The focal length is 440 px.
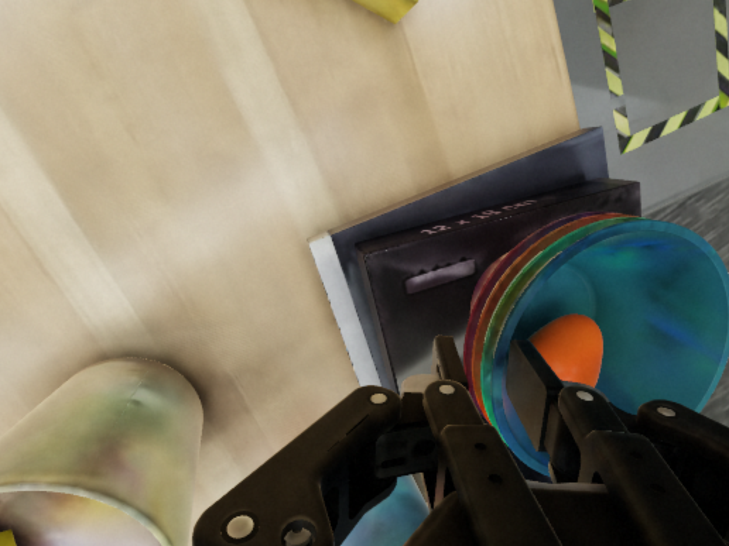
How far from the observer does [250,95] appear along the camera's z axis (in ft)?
0.796

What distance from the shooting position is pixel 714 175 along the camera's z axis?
1572 mm

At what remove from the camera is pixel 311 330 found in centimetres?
28.6

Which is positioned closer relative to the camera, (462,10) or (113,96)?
(113,96)

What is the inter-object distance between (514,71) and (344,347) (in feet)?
0.681

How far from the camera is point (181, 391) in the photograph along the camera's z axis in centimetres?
25.4

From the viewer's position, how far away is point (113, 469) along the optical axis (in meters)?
0.169

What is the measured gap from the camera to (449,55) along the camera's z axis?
0.849 feet

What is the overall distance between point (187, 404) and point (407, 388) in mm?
171

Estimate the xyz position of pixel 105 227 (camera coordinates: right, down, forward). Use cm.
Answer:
(-14.2, -2.5, 24.5)

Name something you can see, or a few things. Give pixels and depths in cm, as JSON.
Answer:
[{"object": "beige cup", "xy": [109, 419], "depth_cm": 19.5}, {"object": "book", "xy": [338, 275], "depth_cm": 26.1}]

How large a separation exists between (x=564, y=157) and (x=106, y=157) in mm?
265

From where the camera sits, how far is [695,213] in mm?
1600

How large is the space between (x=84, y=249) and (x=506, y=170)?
247mm

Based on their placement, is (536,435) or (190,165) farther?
(190,165)

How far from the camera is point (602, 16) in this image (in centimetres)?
131.5

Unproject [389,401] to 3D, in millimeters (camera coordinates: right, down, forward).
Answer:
(6, 33, 111)

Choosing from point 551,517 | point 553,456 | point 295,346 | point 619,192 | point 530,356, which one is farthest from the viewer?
point 295,346
